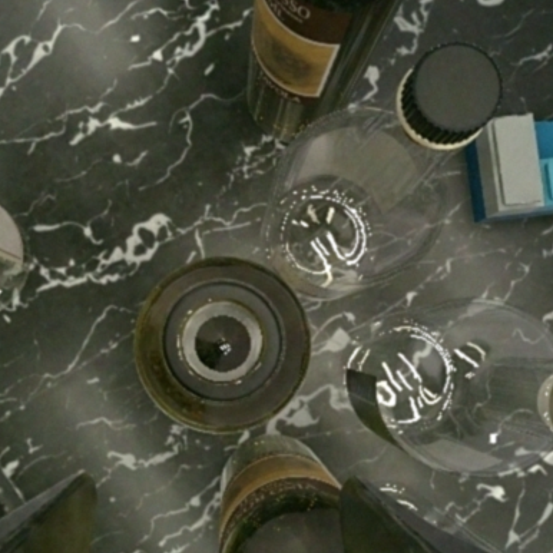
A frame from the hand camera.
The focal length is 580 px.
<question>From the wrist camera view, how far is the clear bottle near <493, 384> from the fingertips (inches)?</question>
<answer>About 6.0 in</answer>
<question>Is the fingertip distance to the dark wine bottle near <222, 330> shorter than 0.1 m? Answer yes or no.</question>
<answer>No</answer>
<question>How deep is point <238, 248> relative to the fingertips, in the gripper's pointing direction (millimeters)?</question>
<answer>About 276 mm</answer>
